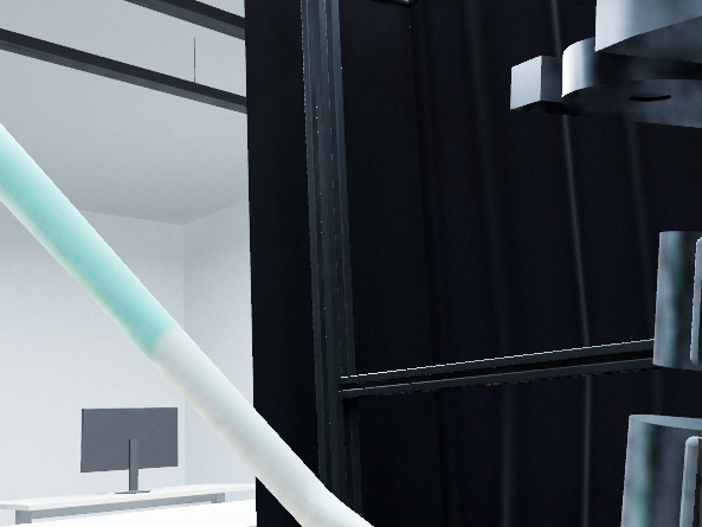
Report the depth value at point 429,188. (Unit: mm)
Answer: 2078
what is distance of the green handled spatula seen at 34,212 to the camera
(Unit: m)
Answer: 0.15
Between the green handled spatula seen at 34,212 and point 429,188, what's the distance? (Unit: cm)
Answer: 195
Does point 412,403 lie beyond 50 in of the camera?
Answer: yes
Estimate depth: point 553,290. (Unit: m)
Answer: 1.77
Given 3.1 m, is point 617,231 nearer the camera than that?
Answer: yes
